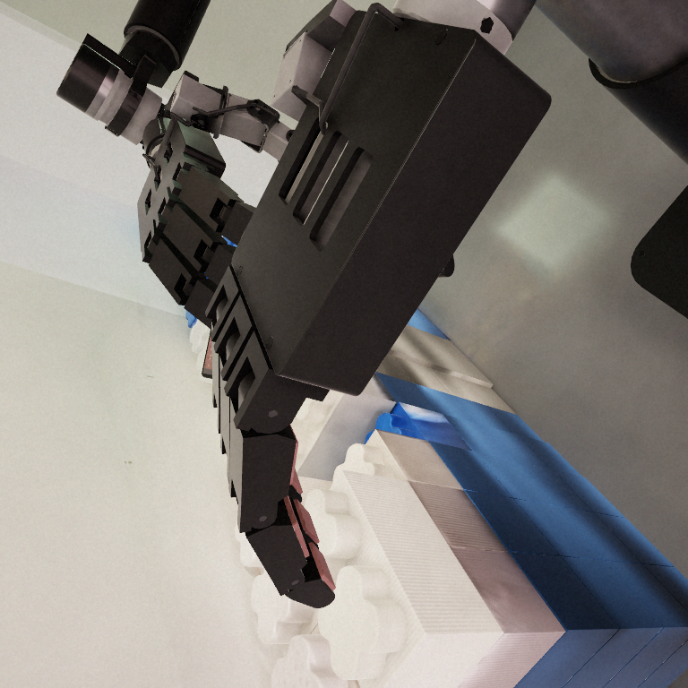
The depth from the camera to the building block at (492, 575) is 862 mm.
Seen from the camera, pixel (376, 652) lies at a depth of 687 mm.
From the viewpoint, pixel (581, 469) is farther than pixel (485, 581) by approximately 686 mm.
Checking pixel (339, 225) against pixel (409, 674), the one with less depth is pixel (339, 225).
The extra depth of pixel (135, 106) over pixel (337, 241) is 457 mm.
